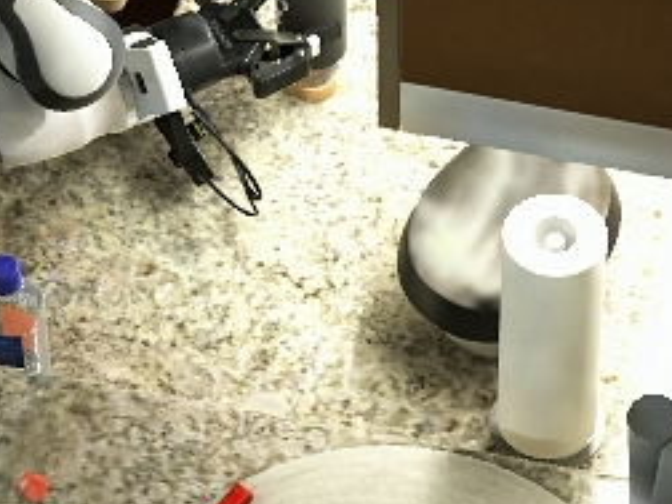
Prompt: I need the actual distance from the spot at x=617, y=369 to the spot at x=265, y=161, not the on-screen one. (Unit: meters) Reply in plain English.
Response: roughly 0.4 m

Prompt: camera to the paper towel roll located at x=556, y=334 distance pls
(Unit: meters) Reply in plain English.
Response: I'd estimate 4.1 m.

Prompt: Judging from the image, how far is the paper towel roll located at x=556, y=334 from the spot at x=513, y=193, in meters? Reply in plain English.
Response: About 0.2 m apart.

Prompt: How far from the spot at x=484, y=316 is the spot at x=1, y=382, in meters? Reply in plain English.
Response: Roughly 0.4 m in a straight line.

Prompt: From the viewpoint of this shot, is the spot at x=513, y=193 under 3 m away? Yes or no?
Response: No

